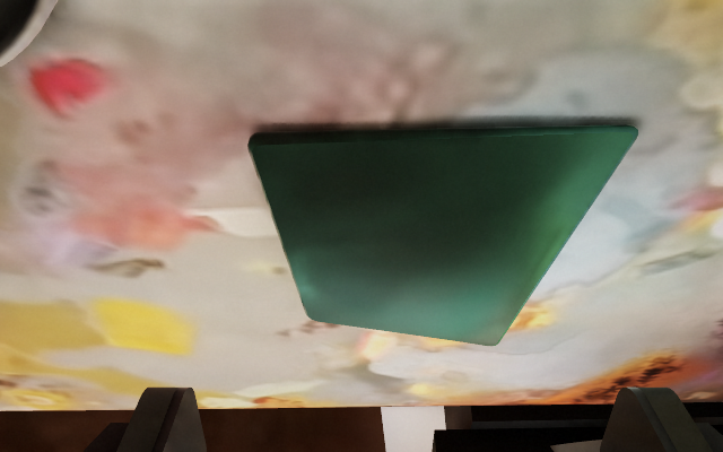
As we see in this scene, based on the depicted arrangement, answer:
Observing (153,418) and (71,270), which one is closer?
(153,418)

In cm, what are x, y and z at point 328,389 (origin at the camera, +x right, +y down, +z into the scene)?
(-1.1, 5.6, 19.3)

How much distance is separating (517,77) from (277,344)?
10.8cm

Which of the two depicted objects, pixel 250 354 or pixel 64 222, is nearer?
pixel 64 222

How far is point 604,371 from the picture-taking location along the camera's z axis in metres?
0.179

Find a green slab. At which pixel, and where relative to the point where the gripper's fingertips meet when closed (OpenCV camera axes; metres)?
(383, 258), offset (-0.003, -0.026, 0.026)

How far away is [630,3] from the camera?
0.257ft

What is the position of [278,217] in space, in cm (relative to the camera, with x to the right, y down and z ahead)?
(-1.7, -0.2, 11.2)

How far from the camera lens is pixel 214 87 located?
9.0 cm

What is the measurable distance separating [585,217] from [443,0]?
2.35 inches

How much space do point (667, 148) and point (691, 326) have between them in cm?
7.7

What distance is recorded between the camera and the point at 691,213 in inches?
4.53

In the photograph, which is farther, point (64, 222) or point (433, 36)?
point (64, 222)

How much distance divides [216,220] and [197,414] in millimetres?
40

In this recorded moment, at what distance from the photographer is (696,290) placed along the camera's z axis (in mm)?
139

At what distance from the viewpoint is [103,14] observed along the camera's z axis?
80 millimetres

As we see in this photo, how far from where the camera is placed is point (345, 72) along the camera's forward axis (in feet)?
0.288

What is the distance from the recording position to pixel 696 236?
0.121 meters
